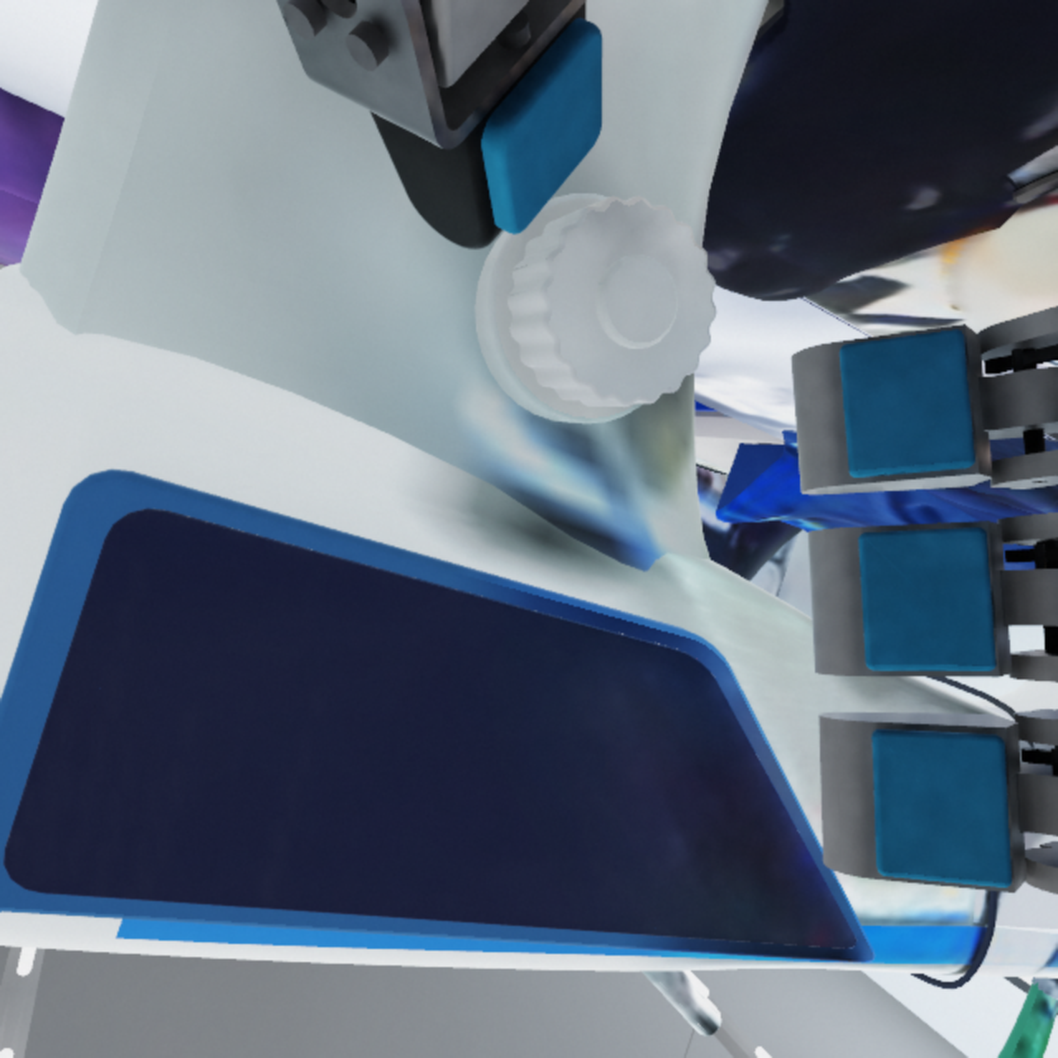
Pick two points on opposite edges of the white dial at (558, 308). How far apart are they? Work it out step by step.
True size ≈ 3.9 cm
Edge pixels: (474, 308), (715, 308)
Size in pixels = 715 - 474 = 241 px
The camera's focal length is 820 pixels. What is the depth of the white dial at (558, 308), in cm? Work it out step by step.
Distance = focal length * true size / size in pixels = 820 * 3.9 / 241 = 13.3 cm
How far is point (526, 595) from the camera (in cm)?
14.6
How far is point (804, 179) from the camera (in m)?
0.23
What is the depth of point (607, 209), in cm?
12.2
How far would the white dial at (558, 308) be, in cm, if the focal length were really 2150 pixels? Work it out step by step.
Distance = focal length * true size / size in pixels = 2150 * 3.9 / 241 = 34.8 cm
